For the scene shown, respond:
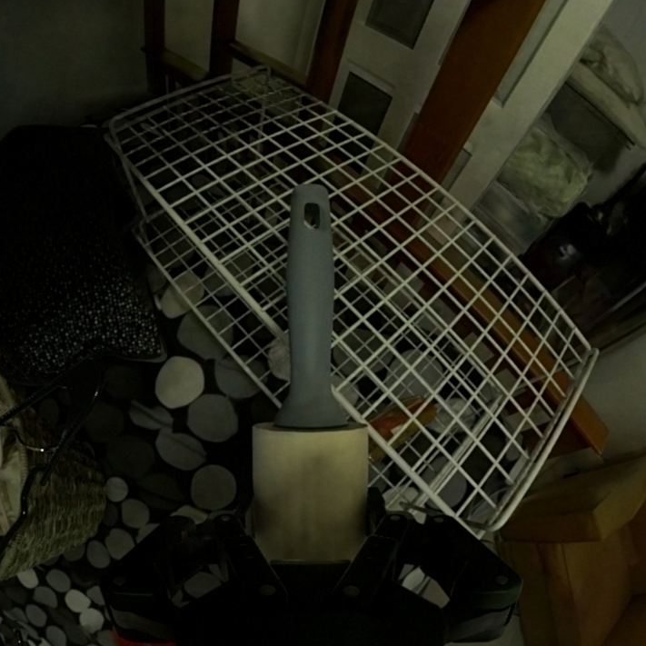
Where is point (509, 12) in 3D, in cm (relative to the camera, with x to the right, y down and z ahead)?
(22.5, -37.0, 28.6)

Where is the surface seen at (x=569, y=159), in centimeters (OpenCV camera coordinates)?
(99.7, -65.9, 114.7)

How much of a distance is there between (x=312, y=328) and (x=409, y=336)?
524 mm

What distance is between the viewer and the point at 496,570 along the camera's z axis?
0.094 m

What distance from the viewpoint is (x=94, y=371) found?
0.227 metres

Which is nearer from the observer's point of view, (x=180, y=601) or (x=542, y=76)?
(x=180, y=601)

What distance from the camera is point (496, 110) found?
102.0 centimetres

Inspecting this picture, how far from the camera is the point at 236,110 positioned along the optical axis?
74.2 centimetres

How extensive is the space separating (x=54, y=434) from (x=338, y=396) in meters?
0.390

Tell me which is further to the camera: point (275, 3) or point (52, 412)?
point (275, 3)

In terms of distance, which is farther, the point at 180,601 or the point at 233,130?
the point at 233,130

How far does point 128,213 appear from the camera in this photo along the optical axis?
590 mm

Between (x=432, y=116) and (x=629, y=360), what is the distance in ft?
4.303

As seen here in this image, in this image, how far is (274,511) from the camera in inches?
6.14

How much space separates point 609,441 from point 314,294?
1.889 meters

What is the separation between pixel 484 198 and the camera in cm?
150.1

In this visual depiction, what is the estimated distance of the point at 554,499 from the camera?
106.3cm
